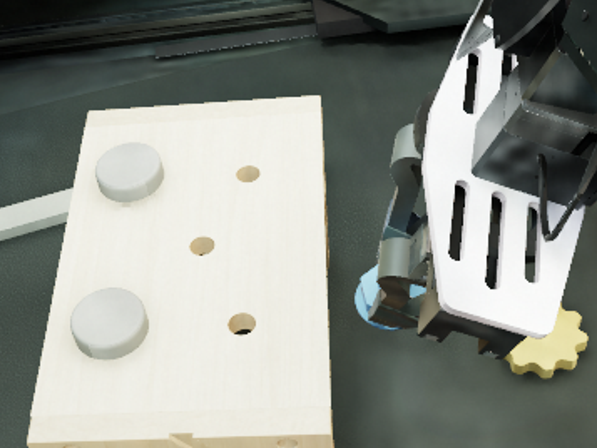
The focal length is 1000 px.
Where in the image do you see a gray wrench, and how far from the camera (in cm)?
[5, 218], 65.9 cm

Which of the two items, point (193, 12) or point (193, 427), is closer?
point (193, 427)

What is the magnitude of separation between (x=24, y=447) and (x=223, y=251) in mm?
183

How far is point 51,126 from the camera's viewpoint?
28.95 inches

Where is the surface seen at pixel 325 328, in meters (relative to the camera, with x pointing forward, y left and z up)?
(0.432, -0.012, -0.045)

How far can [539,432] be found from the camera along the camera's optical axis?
0.536m

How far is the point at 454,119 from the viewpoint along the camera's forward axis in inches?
16.06

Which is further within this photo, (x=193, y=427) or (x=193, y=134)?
(x=193, y=134)

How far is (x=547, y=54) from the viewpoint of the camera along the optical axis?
0.344 metres

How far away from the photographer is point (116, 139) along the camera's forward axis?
20.70 inches

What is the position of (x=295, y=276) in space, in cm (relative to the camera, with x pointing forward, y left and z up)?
(45.3, 0.2, -2.4)

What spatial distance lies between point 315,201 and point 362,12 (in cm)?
29.8

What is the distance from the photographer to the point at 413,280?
41.1 centimetres

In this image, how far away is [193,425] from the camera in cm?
40.3

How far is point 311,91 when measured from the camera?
741mm

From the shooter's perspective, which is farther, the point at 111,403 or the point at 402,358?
the point at 402,358

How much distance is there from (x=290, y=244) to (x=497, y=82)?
11.7cm

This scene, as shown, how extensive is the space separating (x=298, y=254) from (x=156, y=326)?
0.243ft
